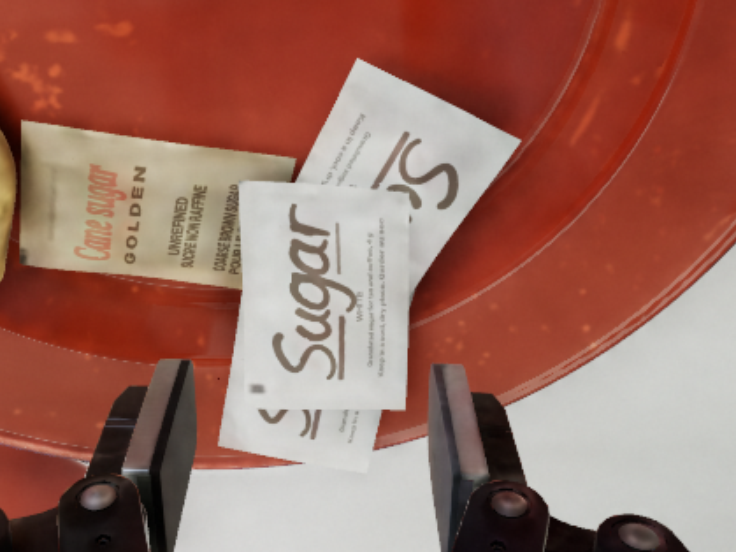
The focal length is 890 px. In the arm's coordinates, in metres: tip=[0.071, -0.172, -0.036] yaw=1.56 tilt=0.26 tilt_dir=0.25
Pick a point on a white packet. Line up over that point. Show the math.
White packet: pixel (353, 329)
Spot straight below the gripper: (301, 280)
Gap right in the picture: about 0.012 m
Gap up in the picture: about -0.013 m
Picture right, in the arm's axes = (cos(yaw), sin(yaw)) = (cos(1.56), sin(1.56)) = (0.011, 1.000)
Picture up, in the arm's axes = (-sin(yaw), cos(yaw)) = (-1.000, 0.011)
Move = gap right * picture right + gap up * picture up = 0.012 * (0.011, 1.000) + (-0.013) * (-1.000, 0.011) = (0.013, 0.012) m
Goal = tip + move = (0.071, -0.172) + (0.013, 0.012) = (0.084, -0.160) m
Length of the move = sqrt(0.013^2 + 0.012^2) = 0.018 m
Lined up to begin with (within 0.02 m)? 0.018 < 0.02, so yes
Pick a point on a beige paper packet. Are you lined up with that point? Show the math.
Beige paper packet: pixel (192, 220)
Spot straight below the gripper: (301, 280)
Gap right in the picture: about -0.025 m
Gap up in the picture: about 0.012 m
Picture right, in the arm's axes = (cos(yaw), sin(yaw)) = (cos(1.56), sin(1.56)) = (0.011, 1.000)
Picture up, in the arm's axes = (-sin(yaw), cos(yaw)) = (-1.000, 0.011)
Move = gap right * picture right + gap up * picture up = -0.025 * (0.011, 1.000) + 0.012 * (-1.000, 0.011) = (-0.012, -0.025) m
Goal = tip + move = (0.071, -0.172) + (-0.012, -0.025) = (0.059, -0.197) m
Length of the move = sqrt((-0.012)^2 + (-0.025)^2) = 0.028 m
Lined up (within 0.02 m)? 0.028 >= 0.02, so no
